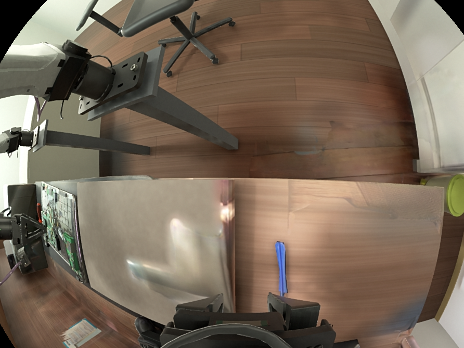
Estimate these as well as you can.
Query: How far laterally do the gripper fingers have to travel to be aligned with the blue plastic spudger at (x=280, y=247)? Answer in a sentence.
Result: Measured sideways from the fingers, the position of the blue plastic spudger is 4.2 cm right.
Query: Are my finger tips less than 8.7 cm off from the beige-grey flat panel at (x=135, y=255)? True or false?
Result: False
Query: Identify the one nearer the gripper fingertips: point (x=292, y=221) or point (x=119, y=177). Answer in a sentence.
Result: Among point (x=292, y=221) and point (x=119, y=177), the end effector's fingertips are closer to point (x=292, y=221).
